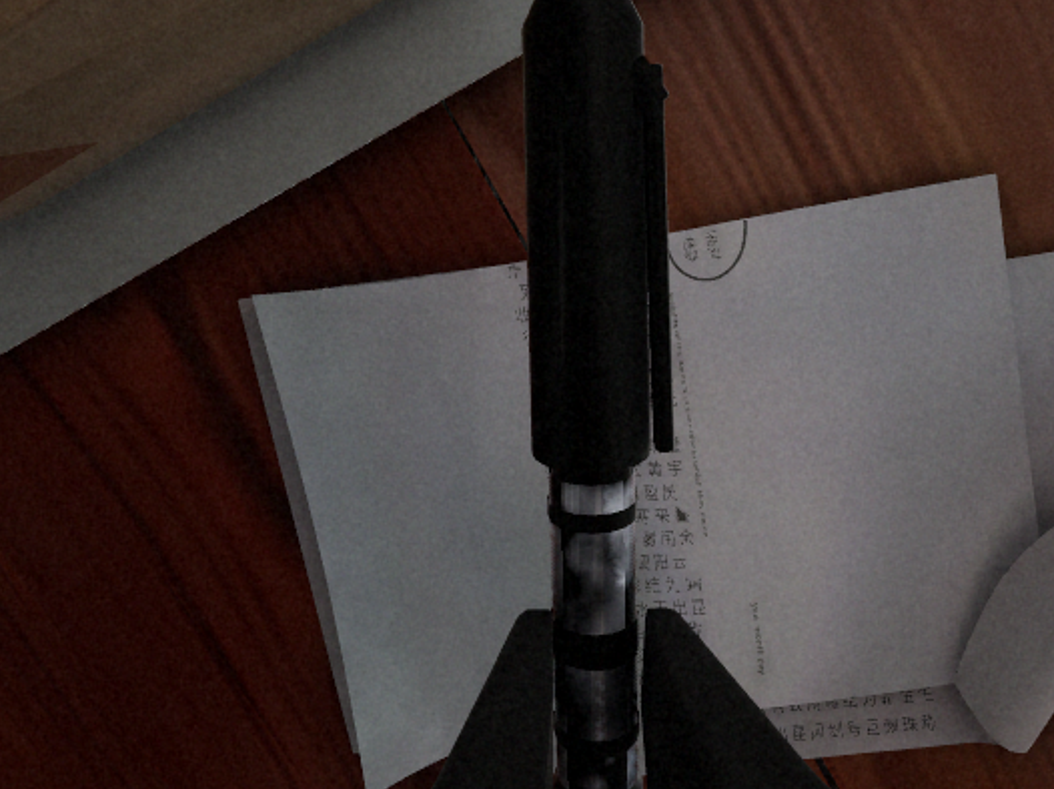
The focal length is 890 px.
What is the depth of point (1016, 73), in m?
0.239
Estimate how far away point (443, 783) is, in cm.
6.0
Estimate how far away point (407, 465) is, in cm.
25.7
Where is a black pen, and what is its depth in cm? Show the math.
Location: (600, 69)
Opposite edges: (531, 449), (674, 445)
Size in pixels = sqrt((674 - 531)^2 + (449 - 445)^2) = 143 px
True size: about 1.4 cm
Distance from the camera = focal length * true size / size in pixels = 890 * 1.4 / 143 = 8.7 cm
